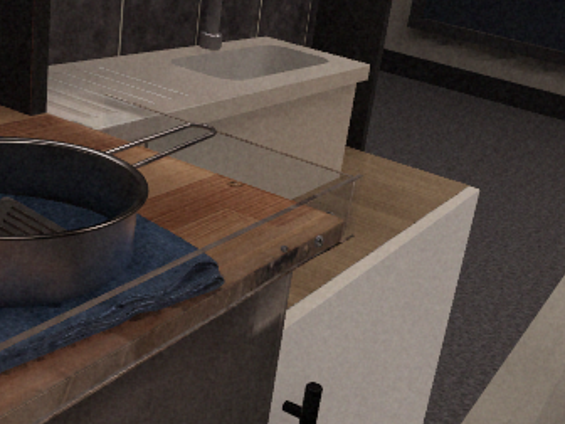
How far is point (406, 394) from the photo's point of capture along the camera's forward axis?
2.841ft

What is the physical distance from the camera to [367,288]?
0.66 m

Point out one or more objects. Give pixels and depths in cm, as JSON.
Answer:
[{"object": "silver pan", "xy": [98, 175], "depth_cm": 34.8}]

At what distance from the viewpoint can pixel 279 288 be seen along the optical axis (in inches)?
16.61

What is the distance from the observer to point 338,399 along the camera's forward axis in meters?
0.68

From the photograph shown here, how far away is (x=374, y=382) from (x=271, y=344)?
0.34 m

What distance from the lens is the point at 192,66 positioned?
712mm

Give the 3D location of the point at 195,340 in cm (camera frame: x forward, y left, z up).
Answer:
(36.5, 3.7, -5.6)

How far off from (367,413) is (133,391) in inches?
18.33

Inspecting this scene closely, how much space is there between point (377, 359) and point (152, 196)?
0.39m

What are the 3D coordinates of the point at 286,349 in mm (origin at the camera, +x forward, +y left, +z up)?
(555, -3, -91)

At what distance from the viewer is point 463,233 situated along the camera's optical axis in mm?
862

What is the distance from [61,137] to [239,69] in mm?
331

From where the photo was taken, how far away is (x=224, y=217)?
0.39 meters

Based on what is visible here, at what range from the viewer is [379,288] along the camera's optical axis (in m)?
0.68
